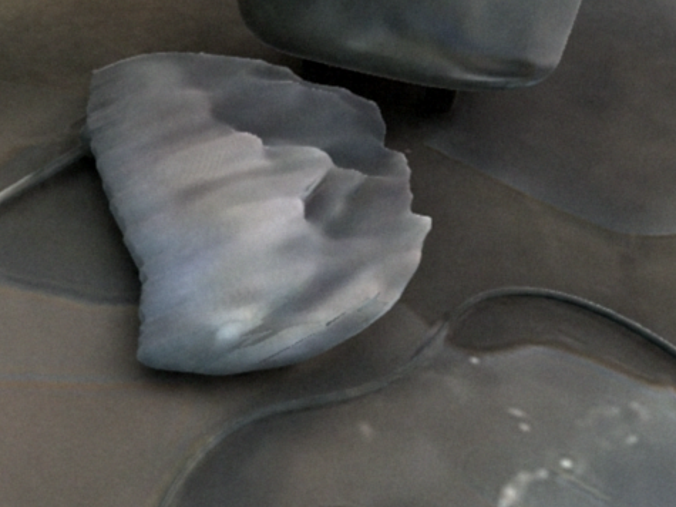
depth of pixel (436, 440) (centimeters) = 19.0
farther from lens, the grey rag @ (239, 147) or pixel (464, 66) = pixel (464, 66)
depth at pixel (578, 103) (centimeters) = 32.5
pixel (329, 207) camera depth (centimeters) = 20.2
